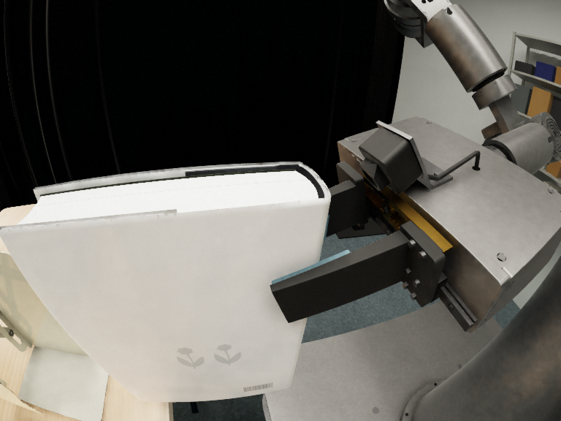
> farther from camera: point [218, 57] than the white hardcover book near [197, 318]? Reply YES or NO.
YES
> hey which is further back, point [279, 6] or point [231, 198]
point [279, 6]
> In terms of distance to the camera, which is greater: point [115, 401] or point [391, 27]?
point [391, 27]
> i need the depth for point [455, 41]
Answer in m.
0.186
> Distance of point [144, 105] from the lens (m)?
1.197
